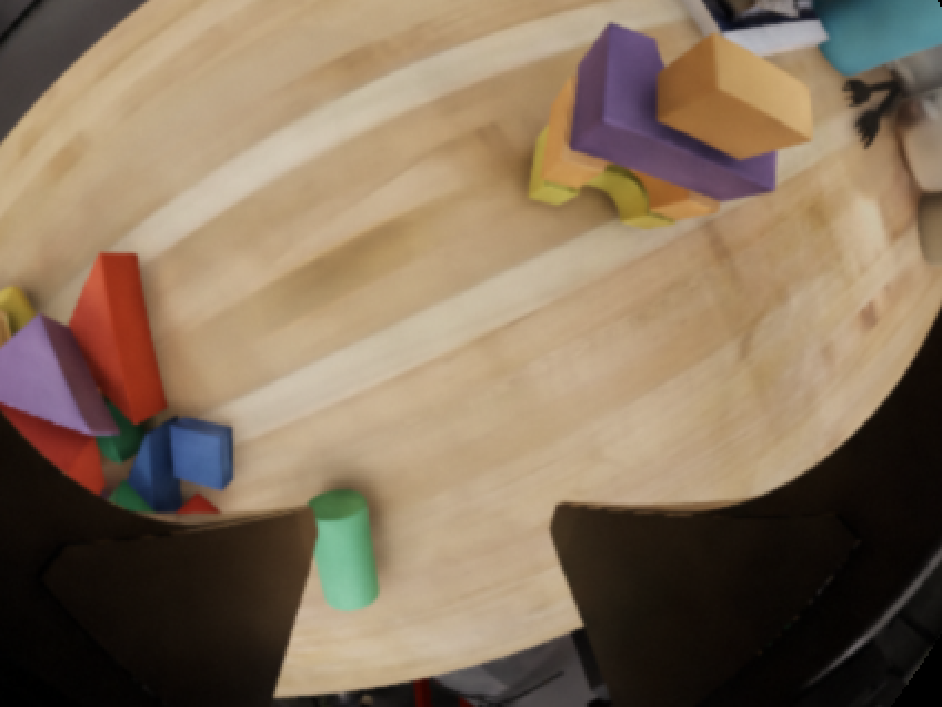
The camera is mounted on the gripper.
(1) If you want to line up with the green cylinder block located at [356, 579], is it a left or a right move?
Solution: Left
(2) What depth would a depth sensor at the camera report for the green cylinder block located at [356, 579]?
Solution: 21.8 centimeters
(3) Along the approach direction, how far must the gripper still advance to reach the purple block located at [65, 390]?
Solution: 6.0 centimeters
